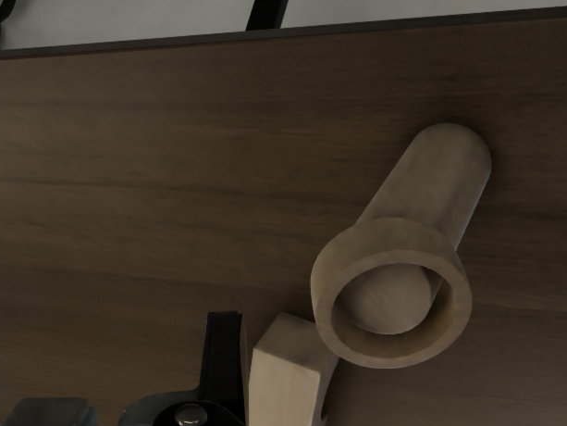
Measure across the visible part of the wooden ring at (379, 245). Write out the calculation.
Real span ≈ 4.0 cm
Edges: (314, 317), (463, 268)
Span in pixels = √((463 − 314)² + (317 − 268)²) = 157 px
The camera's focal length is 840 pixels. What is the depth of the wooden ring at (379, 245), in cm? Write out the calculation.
Depth = focal length × real span ÷ span in pixels = 840 × 4.0 ÷ 157 = 21.4 cm
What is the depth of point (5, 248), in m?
0.420
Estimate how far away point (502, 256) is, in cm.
30.5
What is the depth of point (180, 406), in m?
0.117
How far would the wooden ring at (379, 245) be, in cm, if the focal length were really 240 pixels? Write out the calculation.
Depth = focal length × real span ÷ span in pixels = 240 × 4.0 ÷ 157 = 6.1 cm
